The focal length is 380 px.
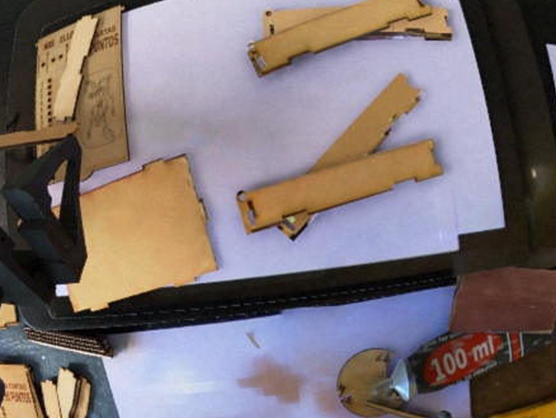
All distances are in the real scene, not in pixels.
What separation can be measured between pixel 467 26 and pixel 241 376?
31.7 centimetres

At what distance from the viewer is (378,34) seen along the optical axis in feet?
0.776

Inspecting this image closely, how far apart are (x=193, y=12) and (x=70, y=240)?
0.185m

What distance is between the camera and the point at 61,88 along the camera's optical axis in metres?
0.258

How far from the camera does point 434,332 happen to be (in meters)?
0.257

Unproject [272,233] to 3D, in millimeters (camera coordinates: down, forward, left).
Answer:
(15, 243, 4)

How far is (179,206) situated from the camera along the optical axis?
0.811ft

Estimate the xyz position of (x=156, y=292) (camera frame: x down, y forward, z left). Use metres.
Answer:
(0.057, 0.250, 0.084)

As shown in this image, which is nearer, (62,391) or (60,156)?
(60,156)

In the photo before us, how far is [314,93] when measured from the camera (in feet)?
0.804

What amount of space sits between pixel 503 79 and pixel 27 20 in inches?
16.86

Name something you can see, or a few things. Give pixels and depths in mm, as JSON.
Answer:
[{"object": "closed laptop", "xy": [389, 273], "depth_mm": 236}]

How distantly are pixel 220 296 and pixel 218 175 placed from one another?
0.079 metres

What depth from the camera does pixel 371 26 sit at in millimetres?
234

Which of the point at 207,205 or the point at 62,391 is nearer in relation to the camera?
the point at 207,205

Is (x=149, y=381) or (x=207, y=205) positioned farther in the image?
(x=149, y=381)

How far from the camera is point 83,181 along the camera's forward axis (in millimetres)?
256

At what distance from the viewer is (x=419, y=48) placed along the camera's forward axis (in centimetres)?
24.0
